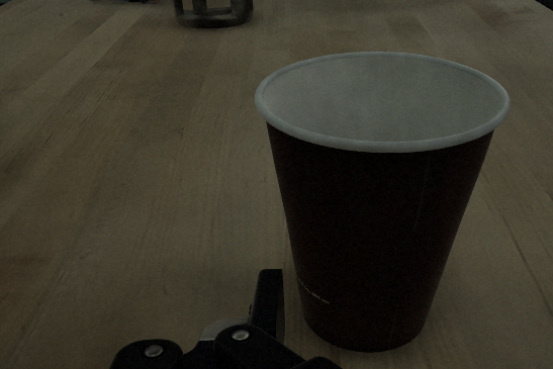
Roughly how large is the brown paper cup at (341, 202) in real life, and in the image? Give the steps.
Physical size ≈ 11.7 cm
Opposite edges: (301, 305), (401, 52)
Apparent size = √((401 - 301)² + (305 - 52)²) = 272 px
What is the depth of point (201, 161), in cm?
37.1
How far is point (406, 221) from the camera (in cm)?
17.2
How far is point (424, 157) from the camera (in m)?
0.15
